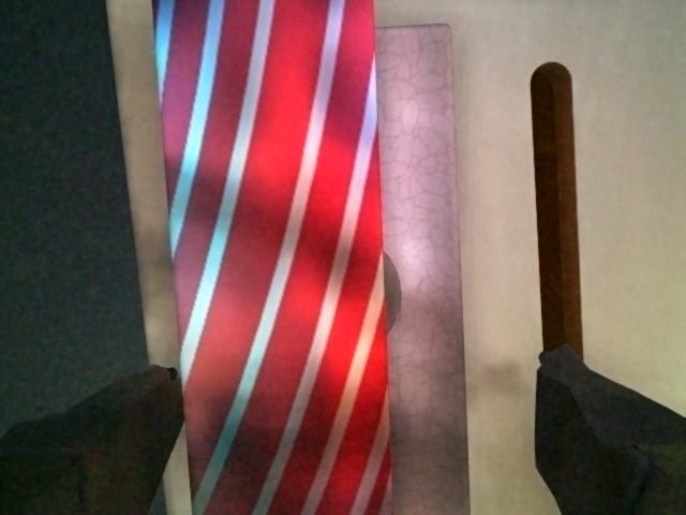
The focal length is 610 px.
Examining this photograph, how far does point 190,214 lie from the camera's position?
7.3cm

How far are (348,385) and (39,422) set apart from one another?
37 millimetres

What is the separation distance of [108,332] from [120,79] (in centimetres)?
13.9

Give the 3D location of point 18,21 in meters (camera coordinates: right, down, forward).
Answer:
(-0.112, -0.081, 0.211)

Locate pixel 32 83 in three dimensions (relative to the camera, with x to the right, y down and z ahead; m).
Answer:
(-0.108, -0.061, 0.213)

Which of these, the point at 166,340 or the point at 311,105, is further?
the point at 166,340

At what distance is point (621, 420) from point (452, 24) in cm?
6.9

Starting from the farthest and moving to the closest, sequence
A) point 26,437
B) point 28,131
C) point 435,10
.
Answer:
point 28,131 > point 435,10 > point 26,437

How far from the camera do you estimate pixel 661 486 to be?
0.198 ft

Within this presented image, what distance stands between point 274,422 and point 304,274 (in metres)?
0.019

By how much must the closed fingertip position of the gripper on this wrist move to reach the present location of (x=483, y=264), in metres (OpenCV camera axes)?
(0.024, -0.017, 0.014)

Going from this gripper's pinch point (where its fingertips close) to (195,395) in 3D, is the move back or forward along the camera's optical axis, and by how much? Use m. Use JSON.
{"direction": "back", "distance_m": 0.019}

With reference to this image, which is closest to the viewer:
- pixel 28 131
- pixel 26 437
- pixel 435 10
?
pixel 26 437

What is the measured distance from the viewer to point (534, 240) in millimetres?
108

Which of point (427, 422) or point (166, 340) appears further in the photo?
point (166, 340)

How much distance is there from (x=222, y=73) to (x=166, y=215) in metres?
0.042

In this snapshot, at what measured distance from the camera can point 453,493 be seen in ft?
0.295

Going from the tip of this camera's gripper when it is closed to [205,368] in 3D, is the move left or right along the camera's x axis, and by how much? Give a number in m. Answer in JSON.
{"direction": "left", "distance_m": 0.018}

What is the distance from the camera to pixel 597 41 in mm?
105

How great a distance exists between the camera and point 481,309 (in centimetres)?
11.0

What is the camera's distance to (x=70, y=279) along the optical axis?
0.221m

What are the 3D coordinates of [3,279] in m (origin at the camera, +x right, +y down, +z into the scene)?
(-0.123, 0.008, 0.221)

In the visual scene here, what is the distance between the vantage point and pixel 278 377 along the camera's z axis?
0.076 metres

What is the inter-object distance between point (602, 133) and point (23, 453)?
99mm

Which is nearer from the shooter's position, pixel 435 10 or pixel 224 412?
pixel 224 412

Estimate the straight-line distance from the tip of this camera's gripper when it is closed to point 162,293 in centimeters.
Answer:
3.8

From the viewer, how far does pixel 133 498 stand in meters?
0.079
